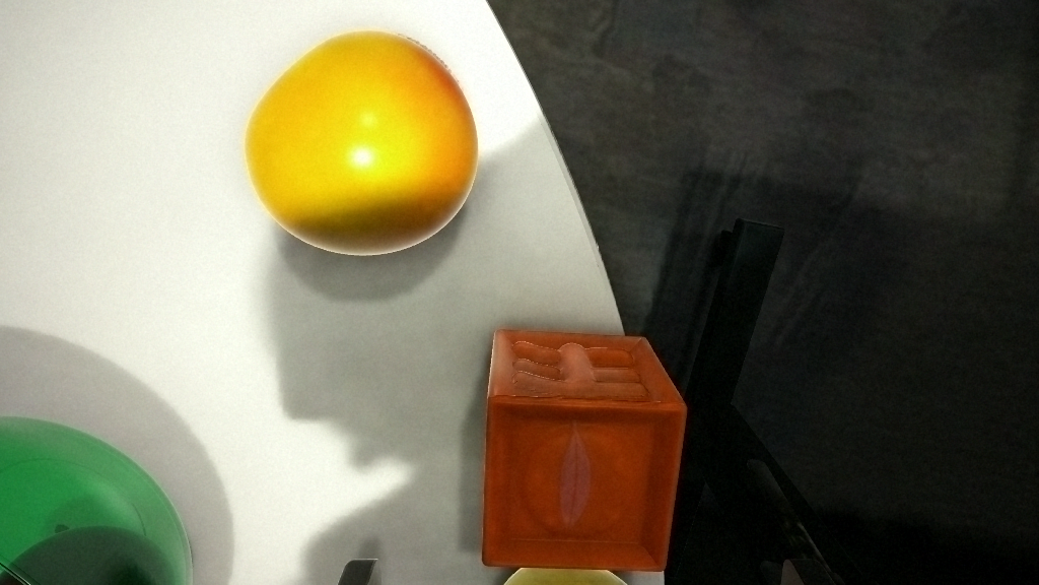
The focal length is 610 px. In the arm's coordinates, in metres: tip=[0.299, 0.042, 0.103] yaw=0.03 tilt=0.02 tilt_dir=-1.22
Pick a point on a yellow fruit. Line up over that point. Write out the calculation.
Yellow fruit: at (352, 138)
Going straight down, the gripper lands at: (565, 493)
Error right in the picture ≈ -0.051 m
Error up in the picture ≈ 0.097 m
Picture right, in the arm's axes = (cos(yaw), sin(yaw)) = (cos(0.03), sin(0.03)) = (1.000, 0.030)
Picture up, in the arm's axes = (-sin(yaw), cos(yaw)) = (-0.030, 1.000)
Move = error right * picture right + error up * picture up = -0.051 * (1.000, 0.030) + 0.097 * (-0.030, 1.000) = (-0.054, 0.095) m
Target = tip + move = (0.299, 0.042) + (-0.054, 0.095) = (0.245, 0.137) m
Length of the move = sqrt((-0.054)^2 + 0.095^2) = 0.109 m
Lined up before the move (within 0.02 m)? 0.109 >= 0.02, so no
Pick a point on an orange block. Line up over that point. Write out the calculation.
Orange block: at (613, 471)
Going straight down, the gripper lands at: (565, 493)
Error right in the picture ≈ 0.012 m
Error up in the picture ≈ 0.007 m
Picture right, in the arm's axes = (cos(yaw), sin(yaw)) = (cos(0.03), sin(0.03)) = (1.000, 0.030)
Picture up, in the arm's axes = (-sin(yaw), cos(yaw)) = (-0.030, 1.000)
Move = error right * picture right + error up * picture up = 0.012 * (1.000, 0.030) + 0.007 * (-0.030, 1.000) = (0.012, 0.007) m
Target = tip + move = (0.299, 0.042) + (0.012, 0.007) = (0.311, 0.049) m
Length of the move = sqrt(0.012^2 + 0.007^2) = 0.014 m
Lined up before the move (within 0.02 m)? 0.014 < 0.02, so yes
